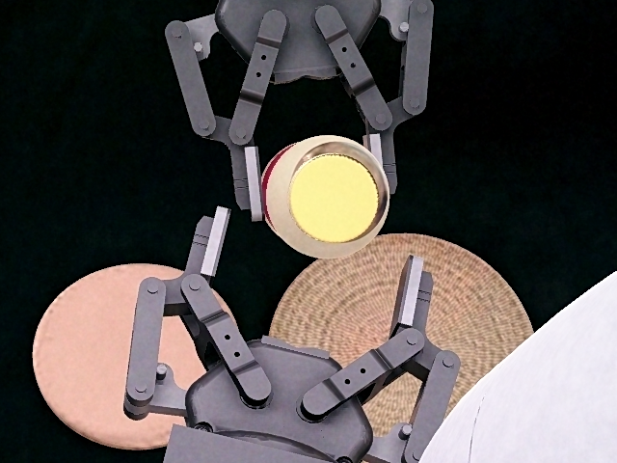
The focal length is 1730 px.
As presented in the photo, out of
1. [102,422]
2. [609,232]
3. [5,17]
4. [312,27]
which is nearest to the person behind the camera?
[312,27]

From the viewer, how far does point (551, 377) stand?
1.208 ft

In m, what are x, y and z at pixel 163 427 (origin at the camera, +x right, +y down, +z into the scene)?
(-0.084, 0.113, 1.002)

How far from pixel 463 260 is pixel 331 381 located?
0.997 ft

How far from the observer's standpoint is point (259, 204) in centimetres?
87.2

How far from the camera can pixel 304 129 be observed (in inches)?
43.48

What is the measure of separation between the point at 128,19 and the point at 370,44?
16.1 cm

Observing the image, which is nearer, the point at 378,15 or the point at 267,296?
the point at 378,15

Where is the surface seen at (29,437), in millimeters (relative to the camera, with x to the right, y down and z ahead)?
(-162, 120, 1007)

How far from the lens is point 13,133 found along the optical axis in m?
1.103

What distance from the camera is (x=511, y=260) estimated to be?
1060mm

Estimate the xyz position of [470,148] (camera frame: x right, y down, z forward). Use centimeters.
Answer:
(10.3, -5.3, 109.8)

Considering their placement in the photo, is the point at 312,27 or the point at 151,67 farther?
the point at 151,67

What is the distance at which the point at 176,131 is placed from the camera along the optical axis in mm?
1104

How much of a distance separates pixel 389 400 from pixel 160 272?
0.161 meters

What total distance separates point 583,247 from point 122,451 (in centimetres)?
30.7

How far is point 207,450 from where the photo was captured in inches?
26.44

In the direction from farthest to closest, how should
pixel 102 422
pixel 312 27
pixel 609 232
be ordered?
pixel 609 232 → pixel 102 422 → pixel 312 27

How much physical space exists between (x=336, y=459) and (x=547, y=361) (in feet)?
1.264

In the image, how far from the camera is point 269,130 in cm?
110.4

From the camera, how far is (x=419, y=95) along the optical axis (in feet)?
2.866

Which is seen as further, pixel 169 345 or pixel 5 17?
pixel 5 17

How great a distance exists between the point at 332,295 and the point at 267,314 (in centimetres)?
4.1
